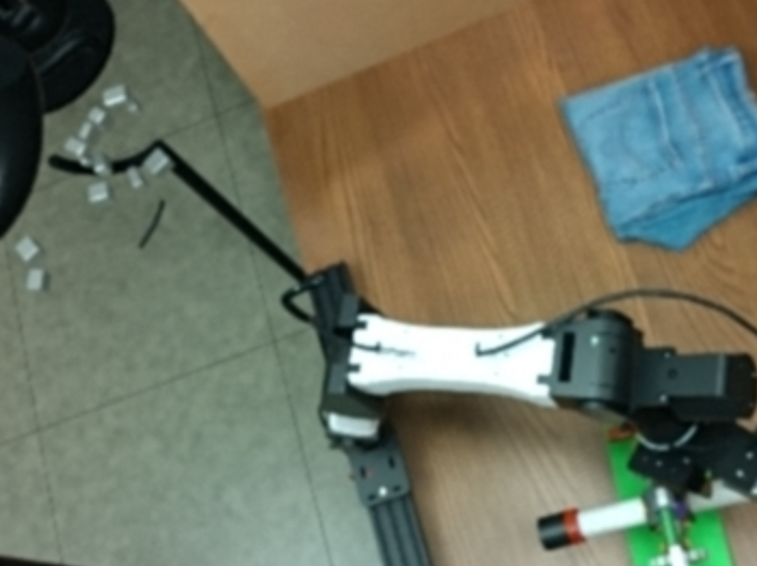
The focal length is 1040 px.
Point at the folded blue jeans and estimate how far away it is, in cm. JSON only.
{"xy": [684, 113], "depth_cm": 134.6}
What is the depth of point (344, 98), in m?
1.543
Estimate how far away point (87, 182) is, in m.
2.521
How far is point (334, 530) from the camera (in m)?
2.166
